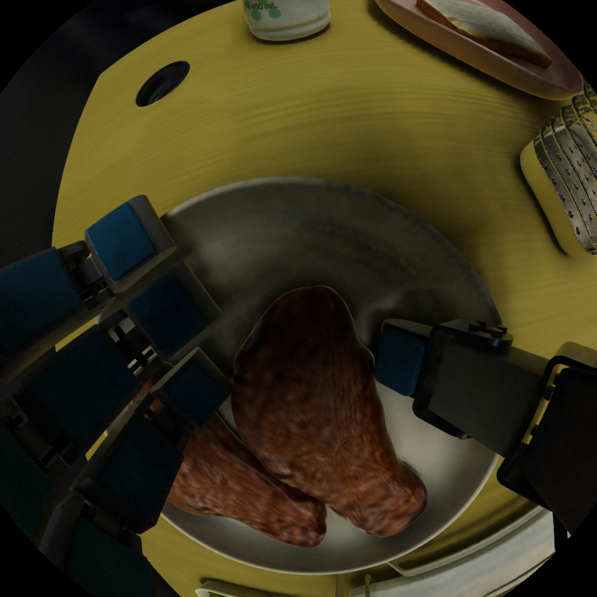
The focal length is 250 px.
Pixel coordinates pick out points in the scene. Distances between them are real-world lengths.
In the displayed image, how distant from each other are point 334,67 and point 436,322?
0.548ft

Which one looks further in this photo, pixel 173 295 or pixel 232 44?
pixel 232 44

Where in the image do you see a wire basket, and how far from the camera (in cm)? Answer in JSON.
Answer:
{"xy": [572, 232], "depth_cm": 7.1}

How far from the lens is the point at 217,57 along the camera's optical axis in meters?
0.128

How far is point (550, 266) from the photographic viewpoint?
91mm

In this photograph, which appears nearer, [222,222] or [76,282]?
[76,282]

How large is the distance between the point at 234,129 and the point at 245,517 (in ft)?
0.743

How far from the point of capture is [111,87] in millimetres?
155

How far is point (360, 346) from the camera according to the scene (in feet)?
0.330

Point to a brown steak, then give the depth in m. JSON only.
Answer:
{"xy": [298, 390], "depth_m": 0.097}

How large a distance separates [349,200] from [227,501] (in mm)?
159

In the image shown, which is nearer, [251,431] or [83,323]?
[83,323]

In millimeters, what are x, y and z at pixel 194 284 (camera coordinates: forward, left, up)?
(83, 37, 5)

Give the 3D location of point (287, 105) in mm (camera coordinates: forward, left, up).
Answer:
(117, 6, 115)

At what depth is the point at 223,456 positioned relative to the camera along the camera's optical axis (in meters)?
0.104

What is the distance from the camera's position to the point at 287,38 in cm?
11.1

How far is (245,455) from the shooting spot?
0.351ft

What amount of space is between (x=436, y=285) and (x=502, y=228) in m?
0.060

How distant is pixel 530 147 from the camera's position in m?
0.076
